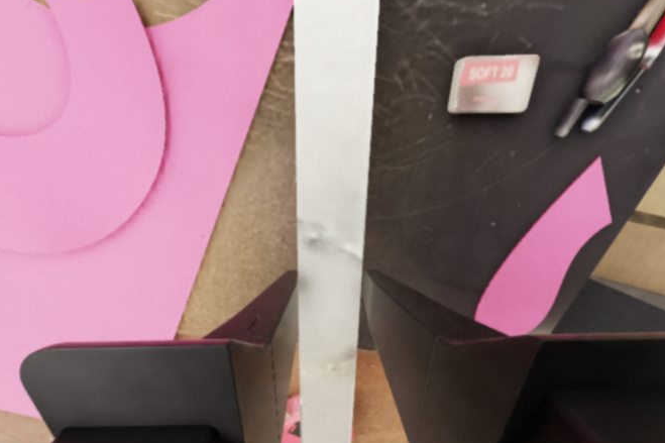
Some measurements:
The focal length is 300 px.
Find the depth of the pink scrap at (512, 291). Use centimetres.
17 cm
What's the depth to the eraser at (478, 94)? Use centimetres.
12 cm
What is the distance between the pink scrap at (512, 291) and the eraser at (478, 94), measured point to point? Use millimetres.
112 mm
